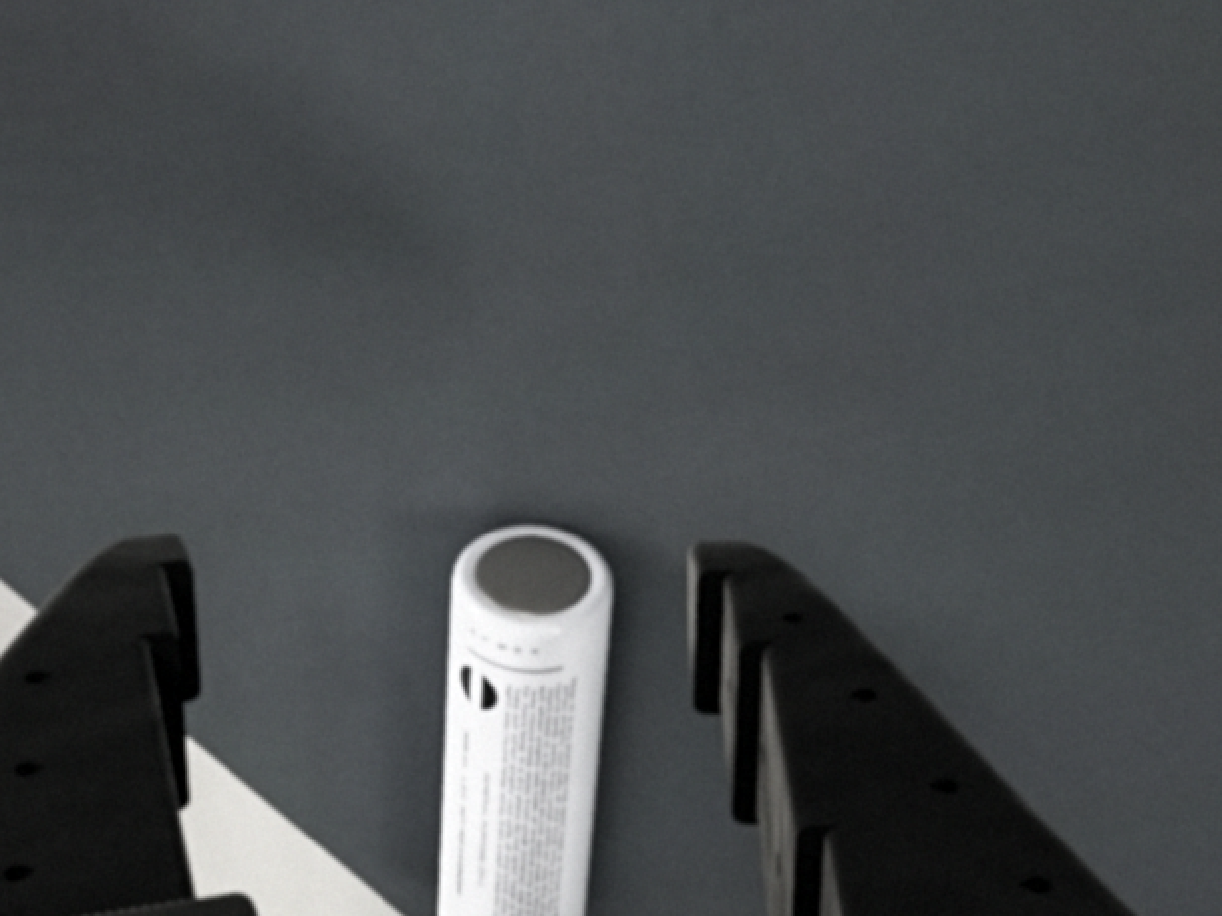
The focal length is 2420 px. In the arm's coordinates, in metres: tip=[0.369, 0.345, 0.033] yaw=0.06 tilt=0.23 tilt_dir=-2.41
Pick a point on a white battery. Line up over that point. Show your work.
White battery: at (531, 690)
Spot straight below the gripper: (561, 260)
Gap right in the image ≈ 0.000 m
Gap up in the image ≈ -0.036 m
Image right, in the arm's axes = (cos(yaw), sin(yaw)) = (cos(0.06), sin(0.06)) = (0.998, 0.060)
Image up, in the arm's axes = (-sin(yaw), cos(yaw)) = (-0.060, 0.998)
Move = gap right × image right + gap up × image up = 0.000 × (0.998, 0.060) + (-0.036) × (-0.060, 0.998) = (0.002, -0.036) m
Target = tip + move = (0.369, 0.345) + (0.002, -0.036) = (0.371, 0.309) m
Length of the move = √(0.002² + (-0.036)²) = 0.036 m
Lined up before moving (within 0.02 m)? 0.036 ≥ 0.02, so no
